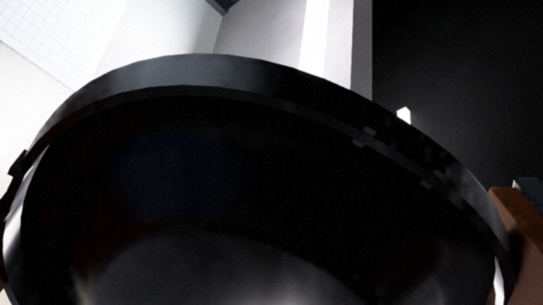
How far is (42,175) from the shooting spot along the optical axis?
0.066m

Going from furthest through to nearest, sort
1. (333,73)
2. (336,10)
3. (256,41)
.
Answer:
(256,41) → (336,10) → (333,73)

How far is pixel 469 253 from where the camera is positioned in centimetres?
6.3

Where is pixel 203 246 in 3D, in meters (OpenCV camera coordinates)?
(-0.007, 0.010, 0.057)

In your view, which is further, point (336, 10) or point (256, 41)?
point (256, 41)

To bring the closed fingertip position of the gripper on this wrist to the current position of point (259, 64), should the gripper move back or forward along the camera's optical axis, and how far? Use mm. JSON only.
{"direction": "back", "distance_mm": 19}

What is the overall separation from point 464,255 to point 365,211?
0.015 meters

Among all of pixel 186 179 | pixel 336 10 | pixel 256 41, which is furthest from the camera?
pixel 256 41

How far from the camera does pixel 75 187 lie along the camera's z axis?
6.5 centimetres

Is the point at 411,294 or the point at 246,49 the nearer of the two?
the point at 411,294

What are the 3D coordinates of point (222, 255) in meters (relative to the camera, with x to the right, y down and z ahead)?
(-0.005, 0.011, 0.057)

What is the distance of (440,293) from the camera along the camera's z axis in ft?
0.216

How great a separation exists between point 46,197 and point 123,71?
23 mm

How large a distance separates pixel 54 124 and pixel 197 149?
0.047 feet

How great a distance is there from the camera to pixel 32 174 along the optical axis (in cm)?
6.5

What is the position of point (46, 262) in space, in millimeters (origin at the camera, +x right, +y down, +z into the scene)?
(-30, 15, 75)

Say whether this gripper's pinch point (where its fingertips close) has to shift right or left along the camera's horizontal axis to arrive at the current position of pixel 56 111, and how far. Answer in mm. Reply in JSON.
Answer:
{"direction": "left", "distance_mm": 18}

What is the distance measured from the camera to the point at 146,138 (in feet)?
0.190

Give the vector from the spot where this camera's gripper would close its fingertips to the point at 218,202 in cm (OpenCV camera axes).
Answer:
(-0.1, -0.5, -1.5)

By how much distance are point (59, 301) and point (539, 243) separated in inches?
2.49

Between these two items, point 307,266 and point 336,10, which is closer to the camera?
point 307,266

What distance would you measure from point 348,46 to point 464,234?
0.436 metres

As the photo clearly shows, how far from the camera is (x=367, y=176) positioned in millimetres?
57

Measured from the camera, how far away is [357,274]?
0.190 feet

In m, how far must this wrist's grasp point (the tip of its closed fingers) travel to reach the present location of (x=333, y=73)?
0.416

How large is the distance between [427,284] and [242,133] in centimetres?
2.8

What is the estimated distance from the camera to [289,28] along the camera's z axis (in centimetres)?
58.7
